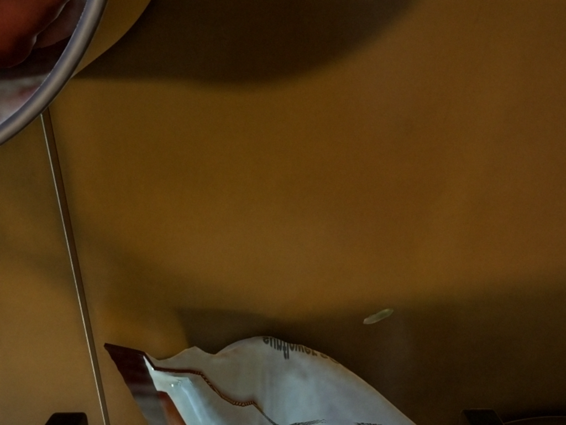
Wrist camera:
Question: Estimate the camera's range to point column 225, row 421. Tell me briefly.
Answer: Looks like 0.081m.

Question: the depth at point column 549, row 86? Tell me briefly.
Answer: Looks like 0.071m.

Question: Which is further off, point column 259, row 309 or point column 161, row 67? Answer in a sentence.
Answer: I'd go with point column 259, row 309.

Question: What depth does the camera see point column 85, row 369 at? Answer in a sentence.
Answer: Its depth is about 0.110m.

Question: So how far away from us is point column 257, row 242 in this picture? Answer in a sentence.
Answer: Point column 257, row 242 sits about 0.088m away.

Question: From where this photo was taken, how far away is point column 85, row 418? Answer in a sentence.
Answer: The camera is 0.097m from point column 85, row 418.

